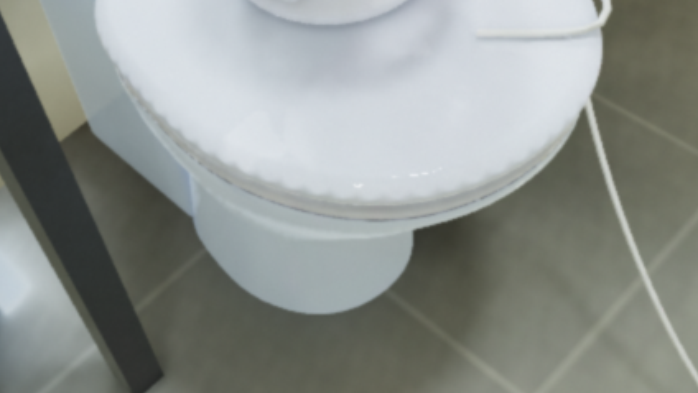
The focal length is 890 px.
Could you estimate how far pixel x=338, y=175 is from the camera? Close to 65 centimetres.
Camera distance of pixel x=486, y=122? I'd say 67 centimetres.
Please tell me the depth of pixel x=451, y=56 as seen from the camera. Its depth is about 71 centimetres.
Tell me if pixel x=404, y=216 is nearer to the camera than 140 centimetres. Yes.
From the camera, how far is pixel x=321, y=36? About 72 centimetres from the camera.
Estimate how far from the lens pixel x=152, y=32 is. It's 73 centimetres away.
